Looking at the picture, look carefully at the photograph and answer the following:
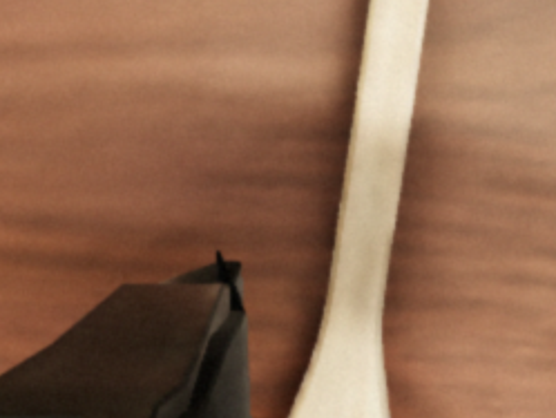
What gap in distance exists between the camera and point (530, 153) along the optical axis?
0.452 ft

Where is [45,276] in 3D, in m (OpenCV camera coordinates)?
(-0.033, 0.010, 0.152)

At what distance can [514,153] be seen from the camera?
138mm

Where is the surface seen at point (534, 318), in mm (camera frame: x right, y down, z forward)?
(38, 16, 144)

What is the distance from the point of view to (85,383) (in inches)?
3.05

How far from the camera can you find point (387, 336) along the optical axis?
0.148m

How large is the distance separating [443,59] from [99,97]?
0.048 meters

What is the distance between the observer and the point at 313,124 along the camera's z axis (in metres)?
0.141

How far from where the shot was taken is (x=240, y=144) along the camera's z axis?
0.143 meters

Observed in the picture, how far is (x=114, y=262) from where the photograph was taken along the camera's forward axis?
15.0cm

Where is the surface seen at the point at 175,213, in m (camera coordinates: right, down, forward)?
(-0.014, 0.001, 0.147)

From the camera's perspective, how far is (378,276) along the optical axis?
0.138 metres

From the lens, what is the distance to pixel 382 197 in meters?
0.135
